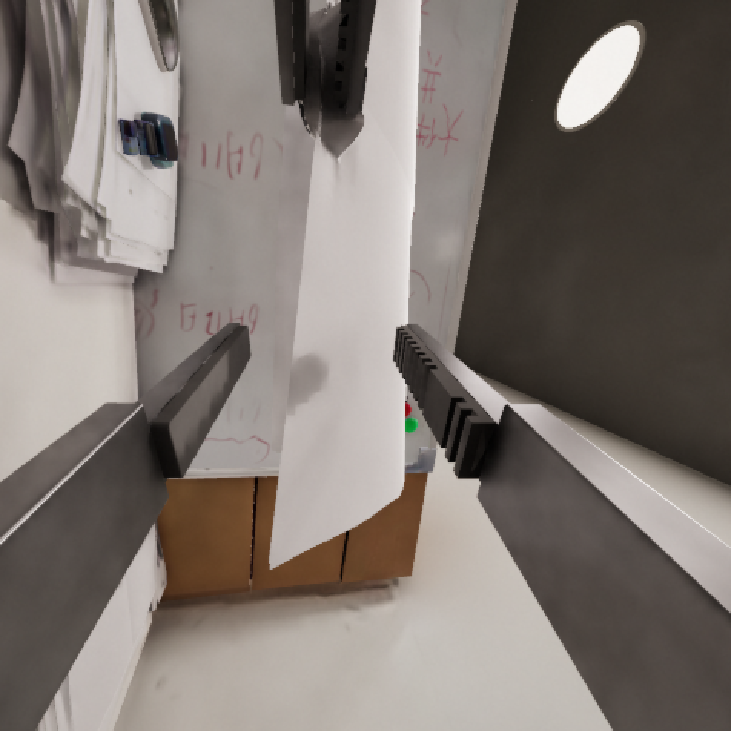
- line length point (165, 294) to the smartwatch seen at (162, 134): 20 centimetres
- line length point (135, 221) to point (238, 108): 23 centimetres
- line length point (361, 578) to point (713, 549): 77 centimetres
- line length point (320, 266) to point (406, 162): 9 centimetres
